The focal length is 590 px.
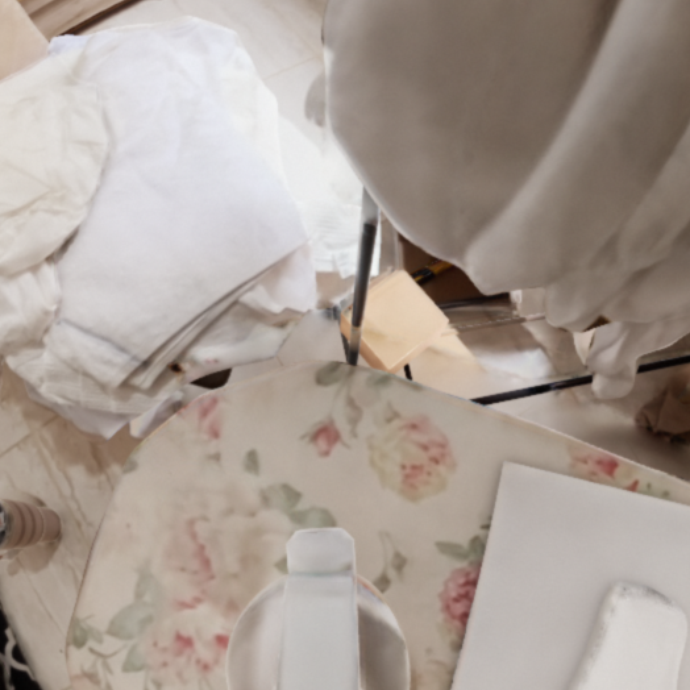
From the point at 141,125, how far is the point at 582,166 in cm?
61.8

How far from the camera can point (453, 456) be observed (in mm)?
380

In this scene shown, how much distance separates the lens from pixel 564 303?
344mm

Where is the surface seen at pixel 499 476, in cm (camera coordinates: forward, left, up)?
(37.7, -10.4, -8.6)

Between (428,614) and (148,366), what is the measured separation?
467mm

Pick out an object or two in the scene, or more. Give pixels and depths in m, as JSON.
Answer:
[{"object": "long black bar", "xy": [364, 242], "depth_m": 0.593}]

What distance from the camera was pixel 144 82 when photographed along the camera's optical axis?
2.299 feet

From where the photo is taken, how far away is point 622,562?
0.356 metres

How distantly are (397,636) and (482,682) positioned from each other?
17.1 cm

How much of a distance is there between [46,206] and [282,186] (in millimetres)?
293

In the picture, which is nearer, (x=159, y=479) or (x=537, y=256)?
(x=537, y=256)

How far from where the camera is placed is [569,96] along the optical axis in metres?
0.199

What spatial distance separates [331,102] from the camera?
27.6 cm

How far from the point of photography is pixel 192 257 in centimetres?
65.5

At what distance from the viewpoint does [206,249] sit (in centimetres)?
66.8

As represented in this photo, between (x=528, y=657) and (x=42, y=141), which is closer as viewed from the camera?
(x=528, y=657)

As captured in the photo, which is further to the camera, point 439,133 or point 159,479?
point 159,479

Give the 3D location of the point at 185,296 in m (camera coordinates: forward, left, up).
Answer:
(0.649, 0.179, 0.057)
